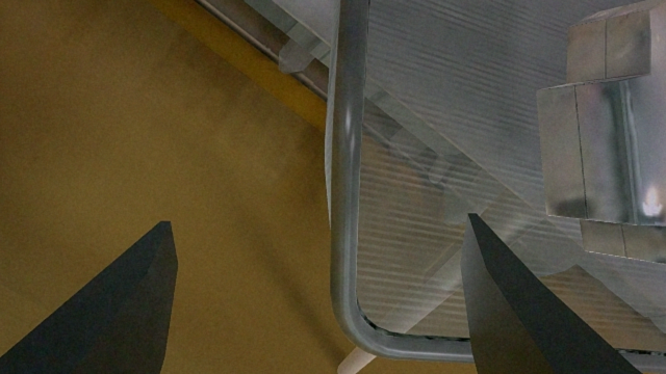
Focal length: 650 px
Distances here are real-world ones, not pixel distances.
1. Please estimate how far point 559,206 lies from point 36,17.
85 centimetres
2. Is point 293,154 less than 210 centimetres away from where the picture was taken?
yep
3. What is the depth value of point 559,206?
17 centimetres
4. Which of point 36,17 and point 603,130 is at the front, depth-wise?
point 603,130
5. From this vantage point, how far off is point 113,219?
86 centimetres
